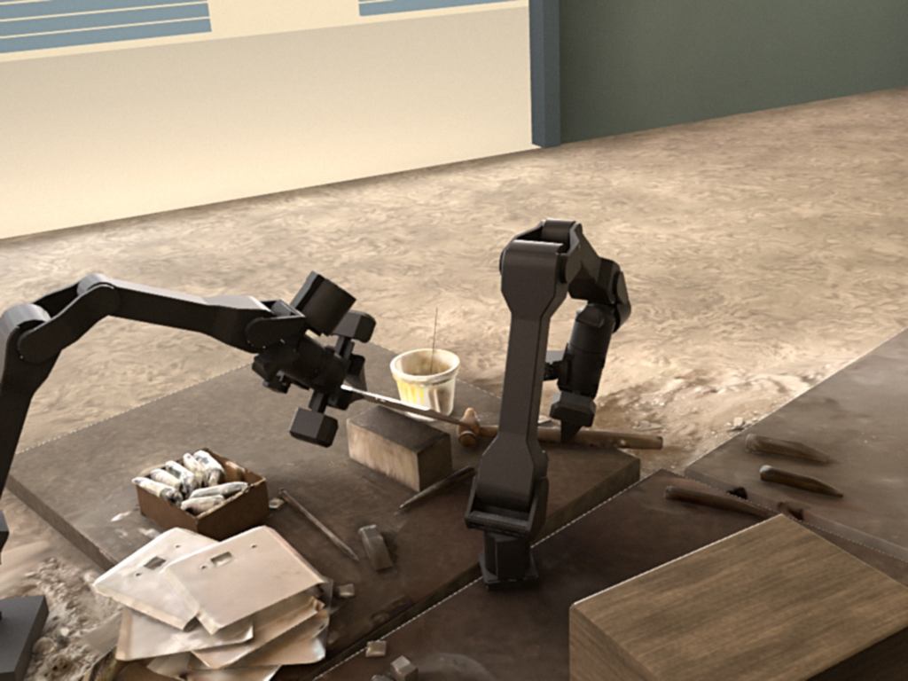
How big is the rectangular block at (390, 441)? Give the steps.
True size ≈ 17.3 cm
Edge pixels: (347, 419), (452, 472)
Size in pixels = √((452 − 347)² + (472 − 419)²) = 118 px
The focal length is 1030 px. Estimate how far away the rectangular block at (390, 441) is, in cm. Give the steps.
Distance = focal length × true size ÷ size in pixels = 1030 × 17.3 ÷ 118 = 151.0 cm
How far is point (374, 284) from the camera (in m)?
2.35
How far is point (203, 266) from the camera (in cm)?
252.9
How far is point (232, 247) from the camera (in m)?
2.65
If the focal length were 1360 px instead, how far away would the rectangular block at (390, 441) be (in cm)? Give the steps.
Distance = focal length × true size ÷ size in pixels = 1360 × 17.3 ÷ 118 = 199.4 cm
